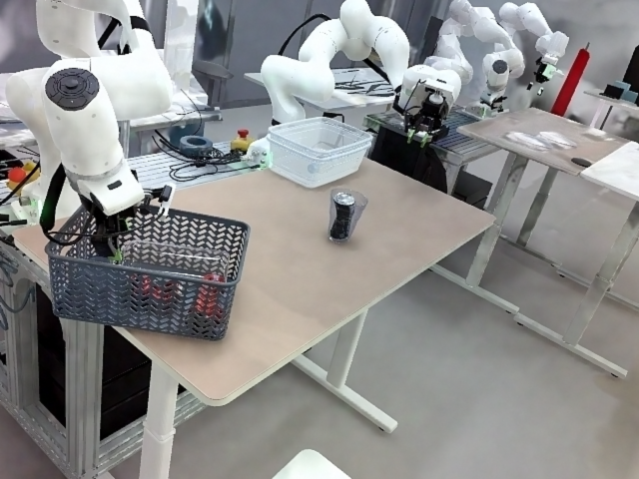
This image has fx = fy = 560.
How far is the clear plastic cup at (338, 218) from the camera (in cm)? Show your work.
Actual span ≈ 13.3 cm
Endpoints: (329, 238), (352, 190)
Span in the image = √((352 - 329)² + (238 - 190)²) = 53 px
Depth = focal length · actual span / span in the image = 560 · 13.3 / 53 = 140.5 cm
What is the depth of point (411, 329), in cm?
263.0
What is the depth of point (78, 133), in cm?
75.4
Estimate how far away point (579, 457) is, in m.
2.129
